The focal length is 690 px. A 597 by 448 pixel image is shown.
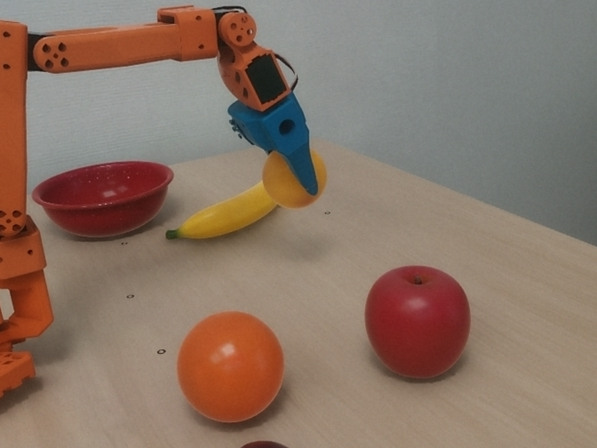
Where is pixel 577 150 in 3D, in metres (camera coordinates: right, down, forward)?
(0.624, -0.164, 1.539)

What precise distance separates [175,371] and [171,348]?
0.035m

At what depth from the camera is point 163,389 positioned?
20.00 inches

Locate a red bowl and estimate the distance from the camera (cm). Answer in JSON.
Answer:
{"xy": [142, 187], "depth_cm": 87.8}

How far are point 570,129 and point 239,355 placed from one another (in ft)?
4.198

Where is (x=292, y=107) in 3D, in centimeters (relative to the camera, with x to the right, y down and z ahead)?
(-0.5, -9.3, 54.4)

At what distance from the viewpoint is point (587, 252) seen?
0.668 metres

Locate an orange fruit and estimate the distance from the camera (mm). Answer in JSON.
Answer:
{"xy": [232, 372], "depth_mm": 430}

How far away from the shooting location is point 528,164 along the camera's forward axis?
58.11 inches

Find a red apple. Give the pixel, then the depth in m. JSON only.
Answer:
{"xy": [436, 325], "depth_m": 0.464}

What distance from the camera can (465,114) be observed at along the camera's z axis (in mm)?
1350

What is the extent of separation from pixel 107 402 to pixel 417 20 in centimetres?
95.2

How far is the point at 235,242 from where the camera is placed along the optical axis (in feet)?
2.474

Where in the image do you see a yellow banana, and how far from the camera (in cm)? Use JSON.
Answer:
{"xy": [213, 220], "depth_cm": 75.5}

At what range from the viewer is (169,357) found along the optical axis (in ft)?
1.797

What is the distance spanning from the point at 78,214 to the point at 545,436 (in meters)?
0.525

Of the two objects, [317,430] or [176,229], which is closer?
[317,430]

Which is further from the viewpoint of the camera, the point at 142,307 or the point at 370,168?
the point at 370,168

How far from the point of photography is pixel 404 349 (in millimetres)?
471

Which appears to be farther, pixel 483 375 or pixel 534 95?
pixel 534 95

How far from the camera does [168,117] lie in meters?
1.067
